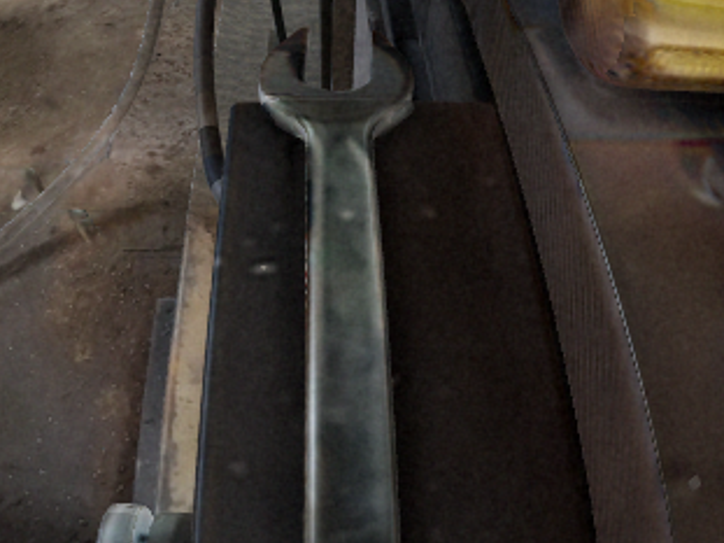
Q: What's the camera's distance to pixel 506,523?
A) 1.7 in B) 2.8 in C) 4.6 in
A: C
Q: Are the camera and pixel 98,415 separated by more than 20 in?
A) No B) Yes
A: B
Q: From the camera, how far is pixel 699,516?
A) 3.0 in B) 4.9 in C) 1.8 in D) 1.1 in
A: A
Q: From where the camera stands, is pixel 611,441 or pixel 310,348 closer?
A) pixel 310,348 B) pixel 611,441
A: B
Q: If you measured from the camera, would pixel 601,36 or pixel 504,75 be closer?
A) pixel 504,75 B) pixel 601,36
A: B
